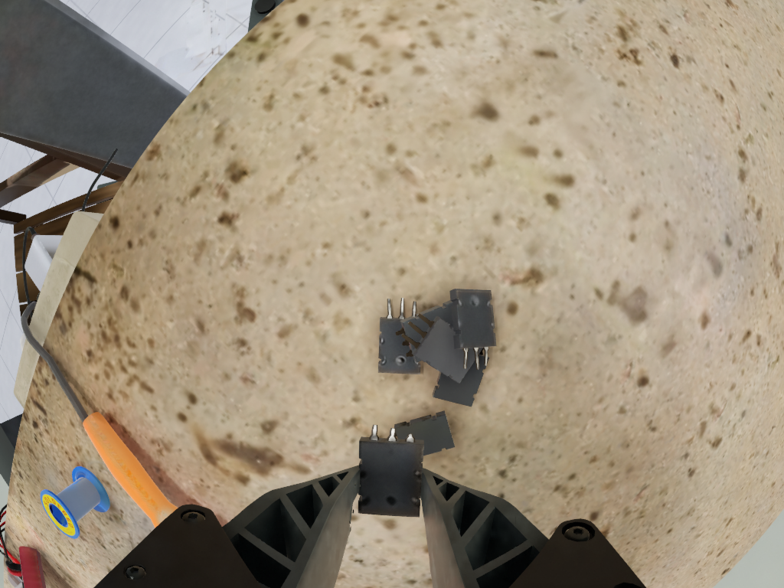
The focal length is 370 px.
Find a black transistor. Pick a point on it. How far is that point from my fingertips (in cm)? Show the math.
Where the fingertips would meet: pixel (390, 473), depth: about 10.8 cm
Black transistor: pixel (473, 335), depth: about 15.4 cm
Ahead = object depth - fingertip depth = 15.4 - 10.8 = 4.6 cm
Right of the fingertips: about 3.5 cm
Down from the fingertips: about -3.9 cm
Distance = sqrt(ahead^2 + right^2 + down^2) = sqrt(4.6^2 + 3.5^2 + (-3.9)^2) = 7.0 cm
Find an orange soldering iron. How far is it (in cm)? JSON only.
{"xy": [129, 471], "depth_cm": 16.2}
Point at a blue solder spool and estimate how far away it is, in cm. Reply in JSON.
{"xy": [57, 510], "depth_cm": 15.6}
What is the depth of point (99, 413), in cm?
17.6
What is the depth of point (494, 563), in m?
0.050
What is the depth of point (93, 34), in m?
0.191
